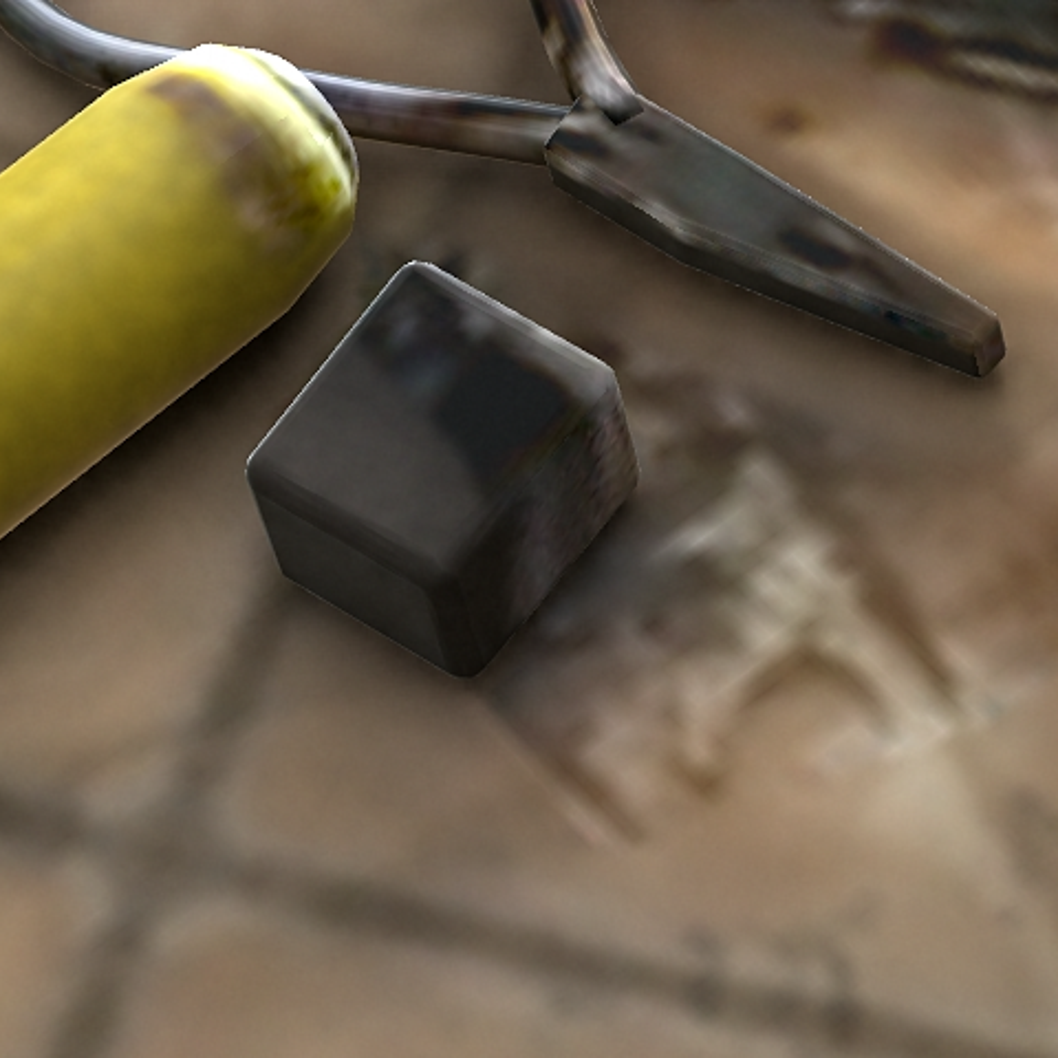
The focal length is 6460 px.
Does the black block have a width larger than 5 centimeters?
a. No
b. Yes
a
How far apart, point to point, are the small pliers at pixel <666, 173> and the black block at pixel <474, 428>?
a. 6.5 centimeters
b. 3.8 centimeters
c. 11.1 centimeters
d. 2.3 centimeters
b
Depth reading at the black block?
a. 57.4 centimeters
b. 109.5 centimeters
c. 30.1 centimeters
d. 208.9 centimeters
a
